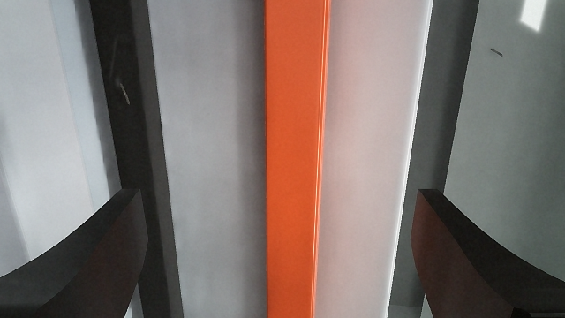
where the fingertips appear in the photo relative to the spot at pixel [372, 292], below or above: Above.
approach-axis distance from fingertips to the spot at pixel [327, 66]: 49 mm.
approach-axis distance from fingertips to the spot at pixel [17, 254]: 16 mm.
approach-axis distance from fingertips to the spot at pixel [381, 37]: 47 mm.
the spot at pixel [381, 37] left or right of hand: Right.
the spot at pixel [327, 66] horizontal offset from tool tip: Right by 18 mm.
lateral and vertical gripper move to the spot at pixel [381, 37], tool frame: Right by 36 mm, up by 42 mm.
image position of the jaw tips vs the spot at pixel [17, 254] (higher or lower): Higher.
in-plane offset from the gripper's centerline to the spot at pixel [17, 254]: Left by 98 mm, down by 31 mm.
